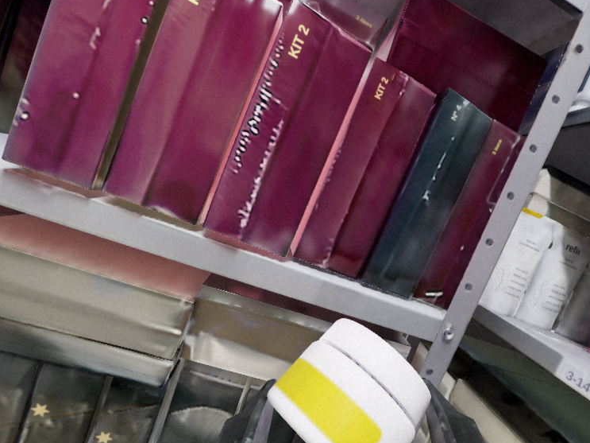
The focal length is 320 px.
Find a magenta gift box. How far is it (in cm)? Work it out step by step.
Position in the image: (268, 206)
Edge pixels: (241, 242), (333, 23)
Span in pixels = √((333 − 241)² + (242 − 23)²) = 238 px
True span ≈ 20.6 cm
Depth = focal length × true span ÷ span in pixels = 320 × 20.6 ÷ 238 = 27.7 cm
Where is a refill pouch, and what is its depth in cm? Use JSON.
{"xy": [556, 260], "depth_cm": 57.9}
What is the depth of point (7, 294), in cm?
28.9
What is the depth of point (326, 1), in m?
0.32
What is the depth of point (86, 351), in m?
0.31
